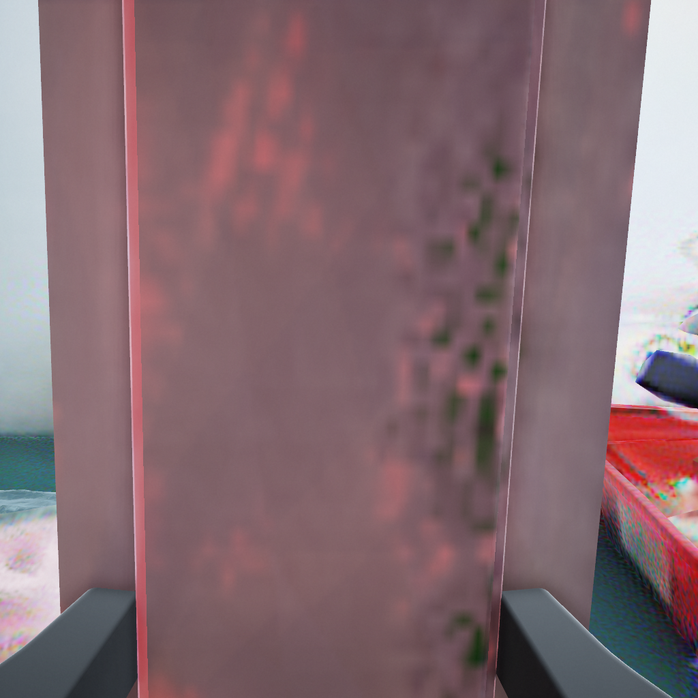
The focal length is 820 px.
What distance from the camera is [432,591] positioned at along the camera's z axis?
85 millimetres

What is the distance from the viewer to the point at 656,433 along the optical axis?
2.563 feet

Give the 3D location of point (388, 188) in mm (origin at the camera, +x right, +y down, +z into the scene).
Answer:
(4, -15, 76)

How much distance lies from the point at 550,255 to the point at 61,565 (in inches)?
2.40

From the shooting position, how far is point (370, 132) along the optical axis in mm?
75

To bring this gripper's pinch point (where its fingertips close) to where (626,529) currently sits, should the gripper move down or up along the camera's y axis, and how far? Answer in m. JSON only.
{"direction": "down", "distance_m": 0.125}

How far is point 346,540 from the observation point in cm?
8.3

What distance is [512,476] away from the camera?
86 millimetres

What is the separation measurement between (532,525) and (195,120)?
0.054 m

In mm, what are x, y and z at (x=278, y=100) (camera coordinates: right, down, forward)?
(-6, -23, 74)

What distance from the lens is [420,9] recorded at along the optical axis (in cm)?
7.4

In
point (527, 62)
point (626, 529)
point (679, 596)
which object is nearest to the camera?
point (527, 62)

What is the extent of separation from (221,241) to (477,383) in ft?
0.093

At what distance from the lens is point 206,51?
0.073 metres

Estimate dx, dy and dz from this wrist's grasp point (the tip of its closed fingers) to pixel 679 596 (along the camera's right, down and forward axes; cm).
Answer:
(24.5, 15.1, 48.6)

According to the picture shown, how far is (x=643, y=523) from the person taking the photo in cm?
65.2

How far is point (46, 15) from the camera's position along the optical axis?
0.077 m

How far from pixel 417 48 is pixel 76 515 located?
0.058 metres

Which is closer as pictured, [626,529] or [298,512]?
[298,512]

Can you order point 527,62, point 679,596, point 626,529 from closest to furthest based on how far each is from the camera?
point 527,62 < point 679,596 < point 626,529

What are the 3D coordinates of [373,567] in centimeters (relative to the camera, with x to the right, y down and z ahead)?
(0.3, 2.2, 8.4)

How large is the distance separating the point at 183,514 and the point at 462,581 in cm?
2.9

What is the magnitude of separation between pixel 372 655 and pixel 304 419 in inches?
1.05

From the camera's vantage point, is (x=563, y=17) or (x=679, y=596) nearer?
(x=563, y=17)

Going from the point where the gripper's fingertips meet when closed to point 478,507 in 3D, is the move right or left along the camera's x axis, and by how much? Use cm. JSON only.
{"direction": "right", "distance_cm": 1.7}

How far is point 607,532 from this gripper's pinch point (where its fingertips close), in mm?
710
